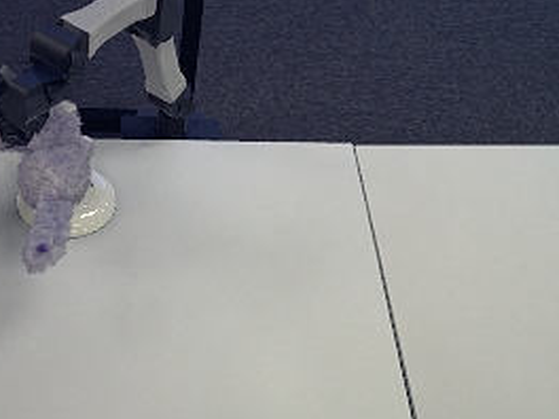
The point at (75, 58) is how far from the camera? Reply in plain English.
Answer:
Close to 1.80 m.
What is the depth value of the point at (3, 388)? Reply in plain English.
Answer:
Its depth is about 1.87 m.
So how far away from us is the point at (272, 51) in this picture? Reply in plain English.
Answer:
About 3.69 m from the camera.
